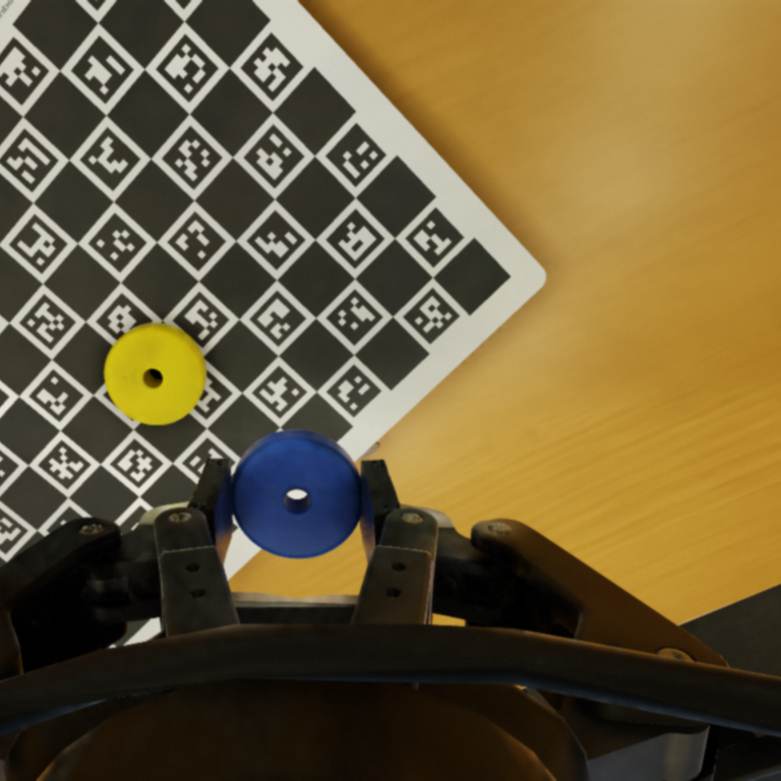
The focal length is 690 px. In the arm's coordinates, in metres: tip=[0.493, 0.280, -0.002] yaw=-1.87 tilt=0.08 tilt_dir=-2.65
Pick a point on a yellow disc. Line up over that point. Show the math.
Yellow disc: pixel (135, 375)
Where the gripper would land: (287, 411)
Error right in the picture: about -0.056 m
Error up in the picture: about 0.017 m
Picture right, in the arm's axes = (cos(yaw), sin(yaw)) = (cos(-1.87), sin(-1.87)) = (-0.295, -0.956)
Picture up, in the arm's axes = (-sin(yaw), cos(yaw)) = (0.956, -0.295)
Move = error right * picture right + error up * picture up = -0.056 * (-0.295, -0.956) + 0.017 * (0.956, -0.295) = (0.033, 0.049) m
Goal = tip + move = (0.493, 0.280) + (0.033, 0.049) = (0.526, 0.329) m
Length of the move = sqrt(0.033^2 + 0.049^2) = 0.059 m
Lined up already (within 0.02 m)? 0.059 >= 0.02, so no
